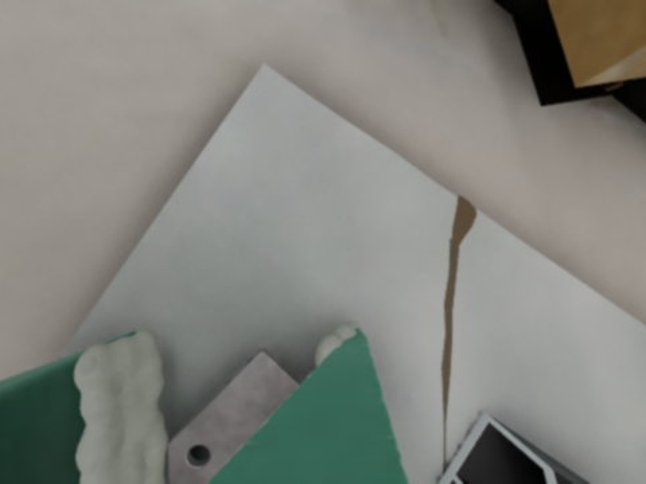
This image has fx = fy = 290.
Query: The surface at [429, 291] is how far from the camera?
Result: Close to 6.6 centimeters.
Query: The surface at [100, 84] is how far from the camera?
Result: Close to 7.9 centimeters.
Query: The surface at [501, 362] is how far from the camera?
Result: Close to 6.6 centimeters.
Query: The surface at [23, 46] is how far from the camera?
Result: Close to 7.9 centimeters.
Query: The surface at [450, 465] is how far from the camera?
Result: Close to 6.4 centimeters.
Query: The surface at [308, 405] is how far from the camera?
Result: Close to 3.2 centimeters.
